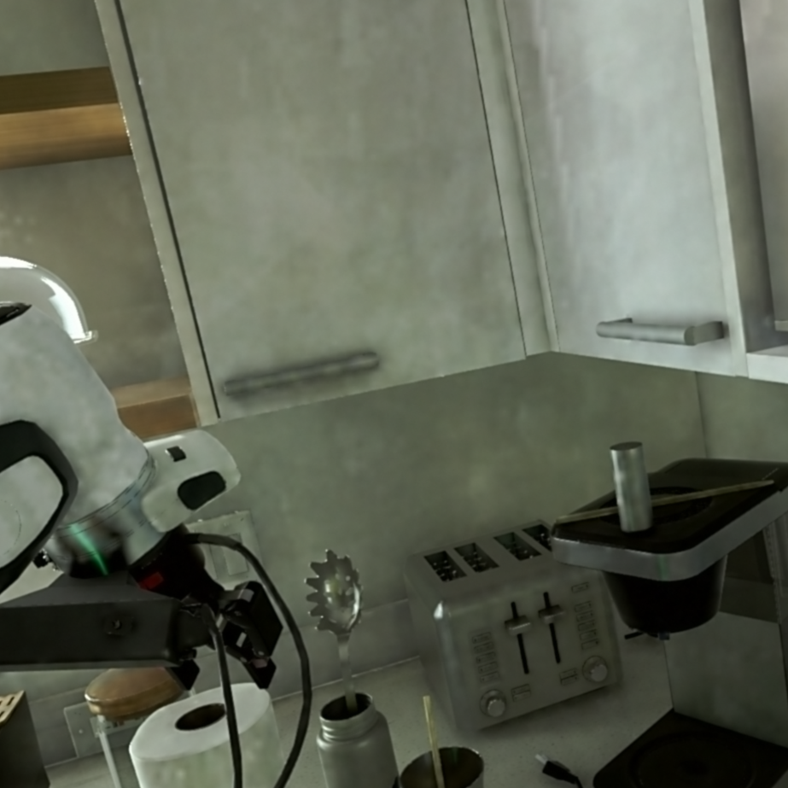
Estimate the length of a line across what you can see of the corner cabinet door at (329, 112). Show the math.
True size ~ 37.0 cm
Edge pixels: (155, 148), (478, 82)
Size in the image = sqrt((478 - 155)**2 + (148 - 82)**2) = 330 px
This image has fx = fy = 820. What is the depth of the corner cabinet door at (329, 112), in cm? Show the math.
Distance = focal length * true size / size in the image = 820 * 37.0 / 330 = 91.9 cm
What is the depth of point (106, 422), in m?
0.513
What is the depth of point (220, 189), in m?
0.905
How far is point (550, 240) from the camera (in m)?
0.964
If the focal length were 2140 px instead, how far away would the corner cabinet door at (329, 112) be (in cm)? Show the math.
Distance = focal length * true size / size in the image = 2140 * 37.0 / 330 = 239.9 cm
